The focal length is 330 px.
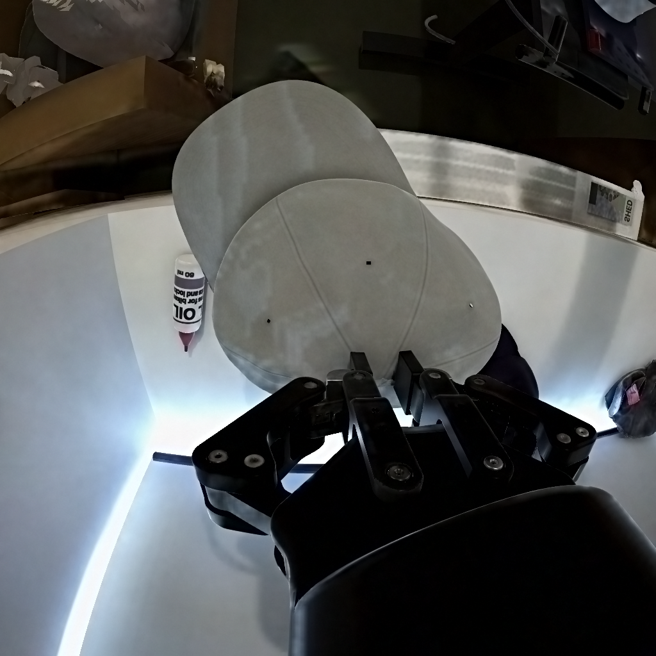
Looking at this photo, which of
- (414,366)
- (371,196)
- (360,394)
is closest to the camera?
(360,394)

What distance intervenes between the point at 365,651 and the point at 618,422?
0.850 metres

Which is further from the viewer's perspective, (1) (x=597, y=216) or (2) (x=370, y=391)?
(1) (x=597, y=216)

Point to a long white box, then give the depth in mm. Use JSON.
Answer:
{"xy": [451, 161], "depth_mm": 494}

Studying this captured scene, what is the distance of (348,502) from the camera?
0.068m

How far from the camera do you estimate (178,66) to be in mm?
542

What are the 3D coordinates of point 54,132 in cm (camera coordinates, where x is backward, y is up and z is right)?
(-40.4, 39.0, -54.6)

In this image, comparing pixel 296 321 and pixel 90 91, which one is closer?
pixel 296 321

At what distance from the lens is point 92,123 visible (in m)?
0.415

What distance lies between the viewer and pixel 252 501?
0.074m

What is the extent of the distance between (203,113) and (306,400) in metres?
0.892

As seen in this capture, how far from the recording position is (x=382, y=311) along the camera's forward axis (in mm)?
151

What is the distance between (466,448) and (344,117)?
0.201 meters

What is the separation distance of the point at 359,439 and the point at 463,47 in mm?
1163

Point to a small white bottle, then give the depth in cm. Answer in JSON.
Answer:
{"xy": [189, 314], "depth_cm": 40.4}

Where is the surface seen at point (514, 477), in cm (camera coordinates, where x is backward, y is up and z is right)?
(-7.2, -4.0, 5.0)

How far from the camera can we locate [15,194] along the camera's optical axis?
0.545m

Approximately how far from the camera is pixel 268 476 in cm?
7.5

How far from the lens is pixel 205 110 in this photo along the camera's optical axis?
2.314ft
